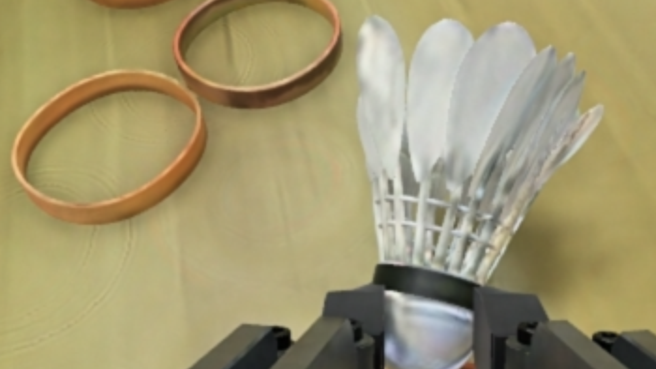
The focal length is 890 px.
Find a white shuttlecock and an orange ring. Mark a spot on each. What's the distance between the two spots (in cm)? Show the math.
White shuttlecock: pixel (497, 100), depth ≈ 20.6 cm
Orange ring: pixel (83, 92), depth ≈ 35.4 cm
Gap in the image plane ≈ 14.5 cm
Depth gap = 35.4 - 20.6 = 14.8 cm
Straight-line distance = √(gap in the image plane² + depth gap²) = √(14.5² + 14.8²) = 20.7 cm
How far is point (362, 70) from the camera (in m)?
0.221
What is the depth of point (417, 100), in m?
0.209
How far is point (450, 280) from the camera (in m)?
0.205
